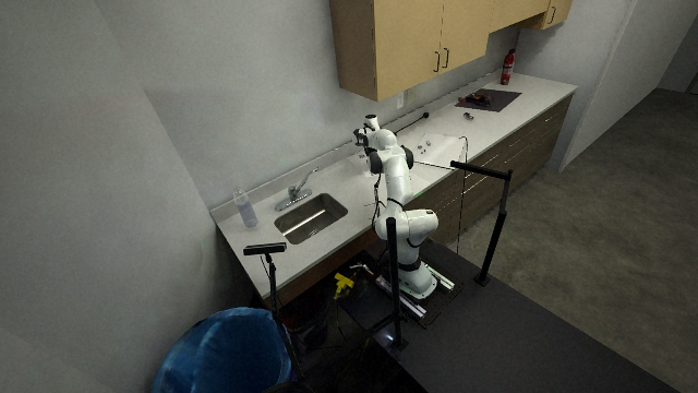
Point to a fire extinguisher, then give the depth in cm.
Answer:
(506, 64), 270.8 cm

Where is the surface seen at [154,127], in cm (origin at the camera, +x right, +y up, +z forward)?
(-84.7, 30.1, 130.5)

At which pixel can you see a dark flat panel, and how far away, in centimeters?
(501, 104), 252.6 centimeters

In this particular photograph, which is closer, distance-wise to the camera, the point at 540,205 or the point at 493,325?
the point at 493,325

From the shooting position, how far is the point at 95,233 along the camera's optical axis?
1.051 metres

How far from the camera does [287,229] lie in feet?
6.052

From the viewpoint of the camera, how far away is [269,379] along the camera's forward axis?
163.0 cm

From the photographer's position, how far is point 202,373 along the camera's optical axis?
1.351 metres

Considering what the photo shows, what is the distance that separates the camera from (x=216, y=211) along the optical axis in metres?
1.706

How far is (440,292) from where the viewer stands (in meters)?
1.420

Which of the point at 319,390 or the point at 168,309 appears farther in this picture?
the point at 319,390

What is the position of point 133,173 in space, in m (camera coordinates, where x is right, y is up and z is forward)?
(-0.864, 0.094, 1.203)

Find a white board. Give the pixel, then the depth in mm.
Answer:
[440, 150], 2086 mm

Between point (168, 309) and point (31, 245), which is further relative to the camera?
point (168, 309)

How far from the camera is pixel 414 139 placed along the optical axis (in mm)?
2246

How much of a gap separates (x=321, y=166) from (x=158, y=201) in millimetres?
991

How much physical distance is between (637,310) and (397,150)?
6.661ft

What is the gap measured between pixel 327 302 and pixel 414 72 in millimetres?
1442

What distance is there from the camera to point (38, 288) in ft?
2.903

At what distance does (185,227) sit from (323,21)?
1281 millimetres

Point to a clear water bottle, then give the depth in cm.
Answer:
[243, 204], 155.7 cm
